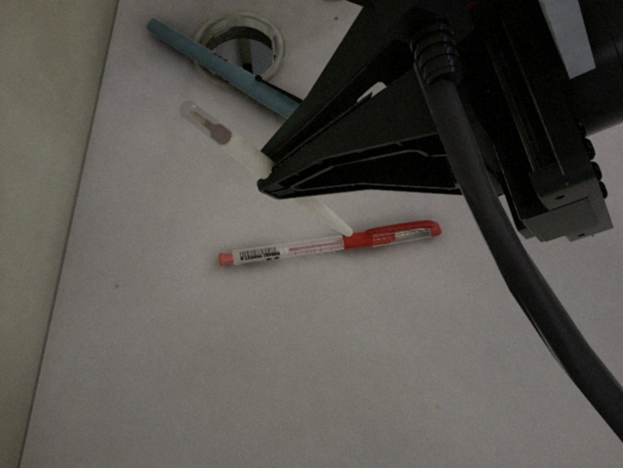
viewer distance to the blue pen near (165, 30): 44.0 centimetres
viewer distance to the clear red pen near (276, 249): 39.0 centimetres
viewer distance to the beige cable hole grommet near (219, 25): 46.0 centimetres
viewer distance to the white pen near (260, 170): 20.4 centimetres
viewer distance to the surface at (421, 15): 10.5 centimetres
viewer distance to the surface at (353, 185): 21.9 centimetres
